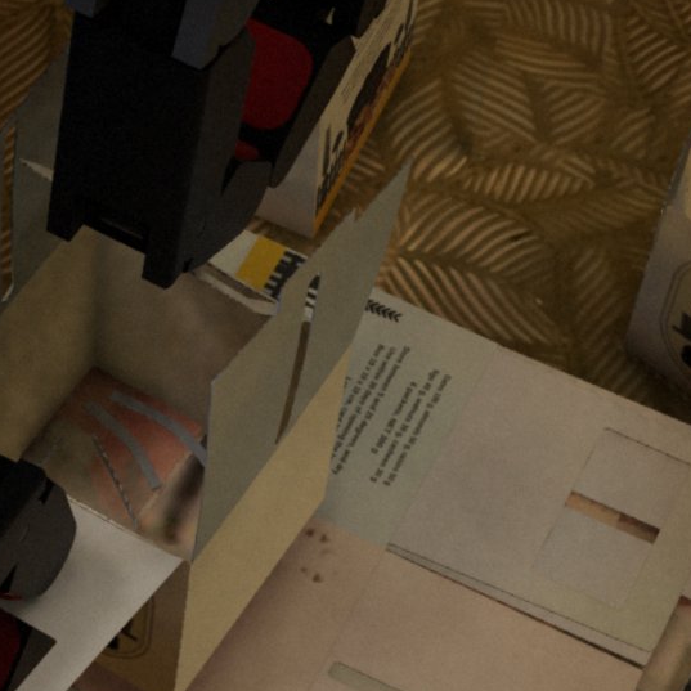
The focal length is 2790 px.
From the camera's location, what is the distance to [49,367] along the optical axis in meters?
0.984

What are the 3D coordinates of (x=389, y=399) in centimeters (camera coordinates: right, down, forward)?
(1.6, 2.0, 105.3)

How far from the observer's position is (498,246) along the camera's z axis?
1132mm

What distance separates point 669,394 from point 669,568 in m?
0.103

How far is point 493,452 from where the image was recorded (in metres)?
1.043

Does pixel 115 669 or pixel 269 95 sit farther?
pixel 115 669

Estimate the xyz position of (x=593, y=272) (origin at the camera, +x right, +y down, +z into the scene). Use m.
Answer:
(0.100, -0.030, 1.129)

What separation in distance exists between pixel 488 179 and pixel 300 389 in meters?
0.295

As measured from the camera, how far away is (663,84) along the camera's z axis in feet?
3.877

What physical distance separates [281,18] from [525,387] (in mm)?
243

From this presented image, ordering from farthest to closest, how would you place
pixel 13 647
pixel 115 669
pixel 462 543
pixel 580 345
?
pixel 580 345 → pixel 462 543 → pixel 115 669 → pixel 13 647

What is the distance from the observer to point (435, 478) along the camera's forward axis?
3.400 ft

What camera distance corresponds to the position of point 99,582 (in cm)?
85.7

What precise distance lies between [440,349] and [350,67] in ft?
0.371

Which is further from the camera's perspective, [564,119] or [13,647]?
[564,119]

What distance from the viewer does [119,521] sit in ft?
3.246

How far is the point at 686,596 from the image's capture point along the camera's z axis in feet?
3.328

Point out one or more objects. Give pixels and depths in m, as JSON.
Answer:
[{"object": "curved strip", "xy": [149, 413], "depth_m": 1.011}]
